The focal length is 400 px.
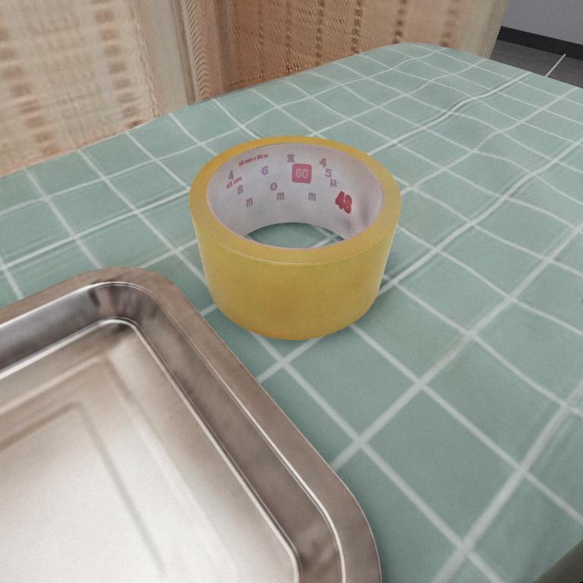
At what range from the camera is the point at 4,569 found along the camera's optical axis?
126 millimetres

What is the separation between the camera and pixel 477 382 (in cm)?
17.6

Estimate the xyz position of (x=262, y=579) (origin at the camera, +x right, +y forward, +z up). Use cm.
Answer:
(-0.9, 12.5, -9.1)

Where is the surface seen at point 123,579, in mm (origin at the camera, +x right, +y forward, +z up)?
(-53, 125, -90)

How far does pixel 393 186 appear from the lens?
7.22 inches

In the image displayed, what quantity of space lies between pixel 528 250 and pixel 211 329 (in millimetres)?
187

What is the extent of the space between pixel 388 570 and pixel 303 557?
28 millimetres

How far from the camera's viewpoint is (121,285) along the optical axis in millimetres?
186

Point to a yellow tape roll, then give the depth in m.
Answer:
(310, 304), 0.169 m

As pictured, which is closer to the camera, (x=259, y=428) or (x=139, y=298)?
(x=259, y=428)

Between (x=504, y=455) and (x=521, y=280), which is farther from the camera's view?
(x=521, y=280)

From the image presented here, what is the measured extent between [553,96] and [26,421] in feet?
1.58

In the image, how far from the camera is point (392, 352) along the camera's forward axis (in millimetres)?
185

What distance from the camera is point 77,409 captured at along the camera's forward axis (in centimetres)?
16.2

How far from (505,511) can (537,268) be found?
0.443ft

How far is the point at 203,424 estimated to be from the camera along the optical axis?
0.16 metres

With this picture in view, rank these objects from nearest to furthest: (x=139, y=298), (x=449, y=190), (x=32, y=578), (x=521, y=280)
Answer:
(x=32, y=578), (x=139, y=298), (x=521, y=280), (x=449, y=190)

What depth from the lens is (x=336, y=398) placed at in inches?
6.68
